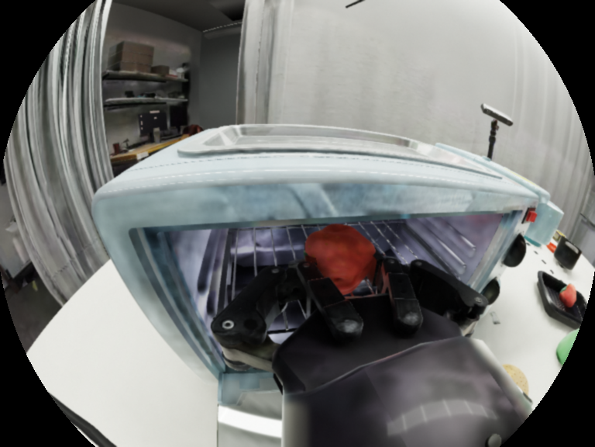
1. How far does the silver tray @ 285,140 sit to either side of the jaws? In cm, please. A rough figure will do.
4 cm to the left.
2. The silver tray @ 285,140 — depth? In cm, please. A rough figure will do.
About 16 cm.
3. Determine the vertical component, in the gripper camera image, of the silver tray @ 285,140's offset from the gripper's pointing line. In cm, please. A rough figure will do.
9 cm up.
